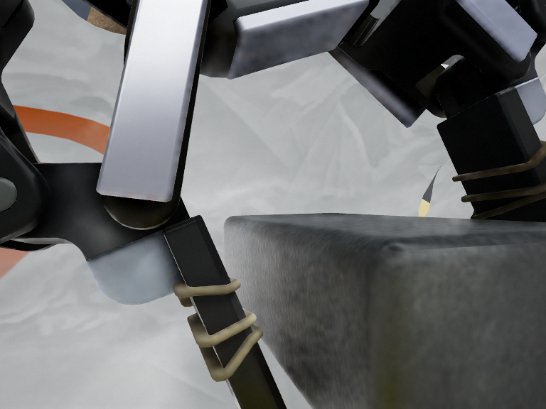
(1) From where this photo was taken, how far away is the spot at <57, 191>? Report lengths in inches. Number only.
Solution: 2.7
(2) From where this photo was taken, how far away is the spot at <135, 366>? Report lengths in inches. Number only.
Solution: 4.8
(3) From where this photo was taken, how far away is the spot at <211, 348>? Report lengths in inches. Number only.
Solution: 2.9
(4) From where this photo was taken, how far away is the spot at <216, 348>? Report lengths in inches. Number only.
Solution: 2.6
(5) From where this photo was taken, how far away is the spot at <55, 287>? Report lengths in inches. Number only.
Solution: 6.0
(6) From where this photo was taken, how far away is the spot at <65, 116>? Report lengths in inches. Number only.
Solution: 6.5
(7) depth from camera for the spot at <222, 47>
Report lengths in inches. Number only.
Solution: 3.1
